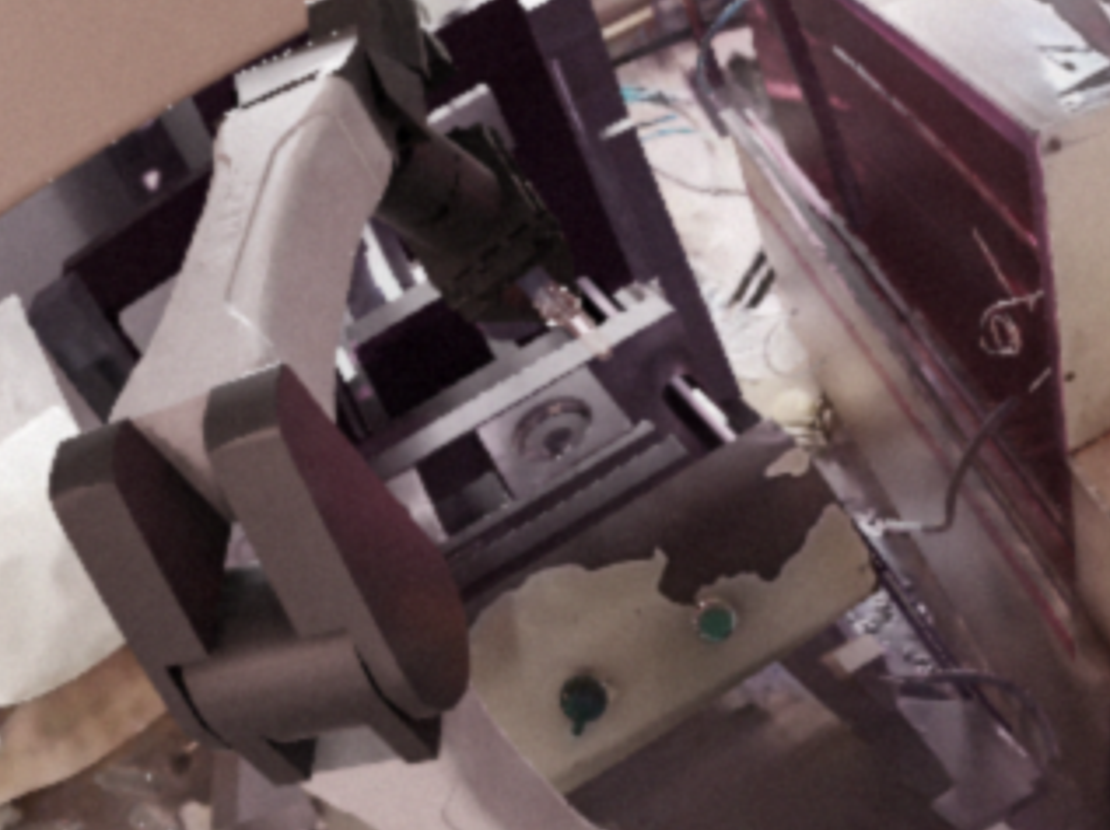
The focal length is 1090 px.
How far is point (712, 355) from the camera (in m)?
1.16
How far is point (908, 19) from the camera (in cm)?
80.5
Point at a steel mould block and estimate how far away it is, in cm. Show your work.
Position in the image: (579, 411)
Opposite edges: (497, 464), (608, 397)
Apparent span = sqrt((608 - 497)**2 + (464 - 397)**2) = 130 px
Actual span ~ 10.0 cm
Depth = focal length * actual span / apparent span = 1090 * 10.0 / 130 = 83.8 cm
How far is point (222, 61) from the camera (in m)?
0.62
